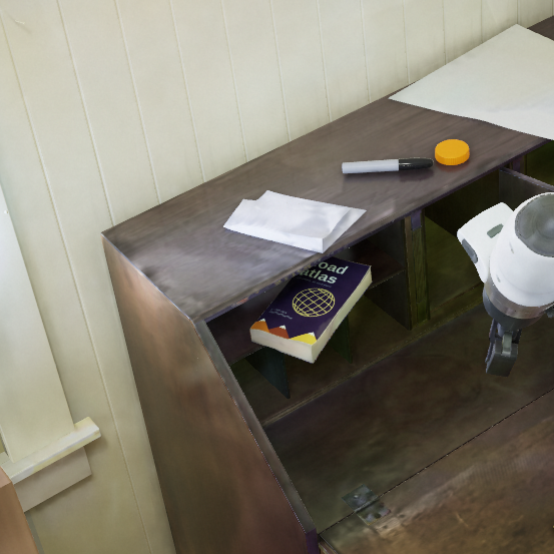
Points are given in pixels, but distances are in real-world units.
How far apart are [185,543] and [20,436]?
0.44 meters

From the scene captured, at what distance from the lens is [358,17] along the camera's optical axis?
2.14m

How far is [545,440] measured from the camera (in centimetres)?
193.3

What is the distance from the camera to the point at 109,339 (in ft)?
7.10

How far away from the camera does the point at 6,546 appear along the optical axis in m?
1.12

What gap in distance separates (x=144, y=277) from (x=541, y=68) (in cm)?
78.4

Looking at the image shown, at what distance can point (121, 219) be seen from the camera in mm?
2060

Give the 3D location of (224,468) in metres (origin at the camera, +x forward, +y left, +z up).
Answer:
(2.006, 0.078, -0.288)

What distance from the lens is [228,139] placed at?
210.7cm

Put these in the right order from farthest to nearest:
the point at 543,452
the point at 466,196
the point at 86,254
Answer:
1. the point at 466,196
2. the point at 86,254
3. the point at 543,452

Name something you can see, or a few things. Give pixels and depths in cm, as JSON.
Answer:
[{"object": "folded white paper", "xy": [286, 211], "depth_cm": 199.7}, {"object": "book", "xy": [296, 310], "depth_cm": 196.2}, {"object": "white paper sheet", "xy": [504, 68], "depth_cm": 224.3}, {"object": "grey marker", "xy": [346, 165], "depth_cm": 205.2}]

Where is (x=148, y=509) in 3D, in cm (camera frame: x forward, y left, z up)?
(241.9, 23.3, -42.2)

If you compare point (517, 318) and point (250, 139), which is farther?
point (250, 139)

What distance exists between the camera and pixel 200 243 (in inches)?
77.49

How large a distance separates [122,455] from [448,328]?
0.61 m

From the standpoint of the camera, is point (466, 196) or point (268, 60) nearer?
point (268, 60)

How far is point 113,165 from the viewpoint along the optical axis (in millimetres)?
2002

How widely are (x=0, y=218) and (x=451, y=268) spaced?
2.516ft
